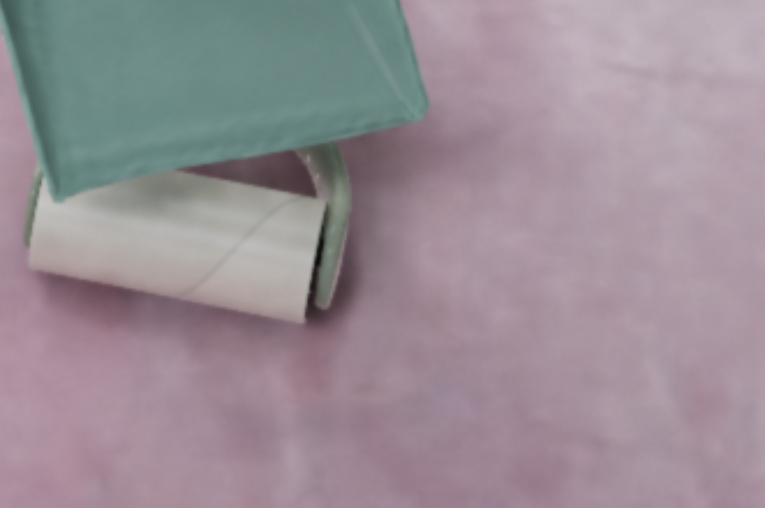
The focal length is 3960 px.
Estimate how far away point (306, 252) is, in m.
1.377
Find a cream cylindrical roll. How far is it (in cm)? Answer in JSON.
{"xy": [167, 243], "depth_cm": 138.2}
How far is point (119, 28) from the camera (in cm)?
136.7
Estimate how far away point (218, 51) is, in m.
1.363
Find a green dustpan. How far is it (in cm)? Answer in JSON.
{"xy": [160, 35], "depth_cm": 136.6}
